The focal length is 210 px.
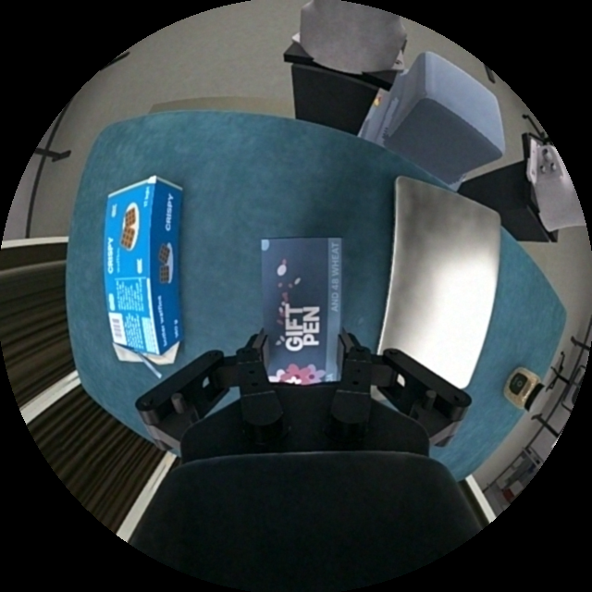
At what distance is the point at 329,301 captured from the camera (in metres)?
0.130

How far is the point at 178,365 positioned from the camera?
10.86 inches

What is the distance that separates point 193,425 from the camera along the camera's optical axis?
0.054m

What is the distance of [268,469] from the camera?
0.021 m

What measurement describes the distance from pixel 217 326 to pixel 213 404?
177mm

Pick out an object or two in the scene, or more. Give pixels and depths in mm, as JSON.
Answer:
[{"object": "blue cookie box", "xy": [136, 311], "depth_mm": 196}, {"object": "clear jar", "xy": [511, 385], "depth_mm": 244}, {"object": "silver laptop", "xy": [436, 254], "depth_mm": 212}]

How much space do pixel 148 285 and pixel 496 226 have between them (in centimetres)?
48.5

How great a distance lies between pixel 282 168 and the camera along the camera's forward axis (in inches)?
8.43

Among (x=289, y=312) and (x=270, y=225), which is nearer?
(x=289, y=312)

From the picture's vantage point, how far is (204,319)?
257 millimetres

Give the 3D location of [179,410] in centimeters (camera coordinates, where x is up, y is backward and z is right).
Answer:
(-4.6, -6.5, -4.7)

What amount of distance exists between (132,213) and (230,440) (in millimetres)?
251

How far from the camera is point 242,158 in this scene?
21.2 cm

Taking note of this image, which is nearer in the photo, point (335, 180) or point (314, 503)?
point (314, 503)

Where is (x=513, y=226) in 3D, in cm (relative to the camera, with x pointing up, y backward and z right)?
(16.7, -27.2, 52.2)

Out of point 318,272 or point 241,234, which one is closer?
point 318,272

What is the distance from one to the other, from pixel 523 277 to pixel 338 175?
0.400 meters

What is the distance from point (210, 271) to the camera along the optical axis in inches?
9.58
